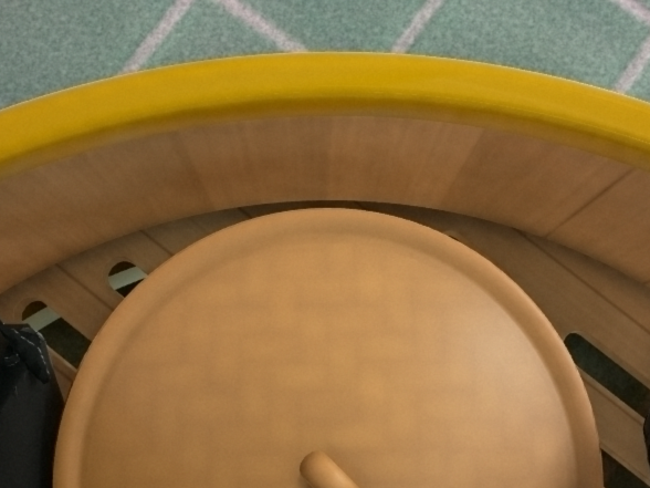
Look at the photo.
Should the hand be moved left or right to match up with point (503, 72)?
From what I can see, right.

What's the sideways correction so the jaws line up with point (0, 63)? A rough figure will do.
Just about 3 in left.

Quick one: fingertip distance to point (446, 211)? A rough figure will do.
Close to 2 in.

7 in forward along the gripper axis — would that still leave it short of point (0, 63)? Reply YES or NO.
NO

